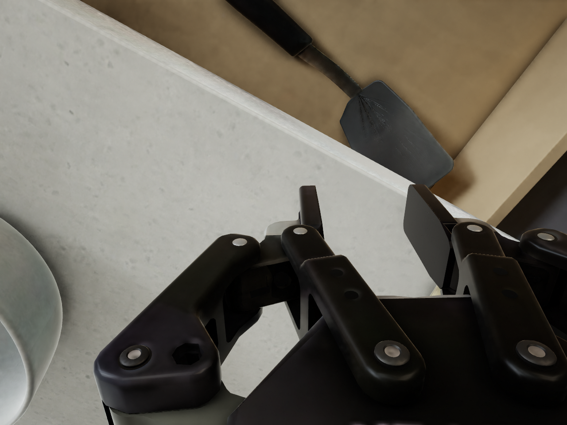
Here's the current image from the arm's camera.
Which is farther from the spot the photo was taken from, point <336, 373> or the black spatula at <392, 125>? the black spatula at <392, 125>
Work out how far point <9, 324> is from the camera's viewpoint. In cm, please. 21.0 centimetres
Of point <397, 298> and point <437, 6>, which has the smaller depth? point <397, 298>
Tell me whether point <263, 309> is closer to the camera than point <295, 358>. Reply YES or NO. NO
Work out how far point <320, 287> is from the camera's viewpoint. In cm, please. 8.9 centimetres
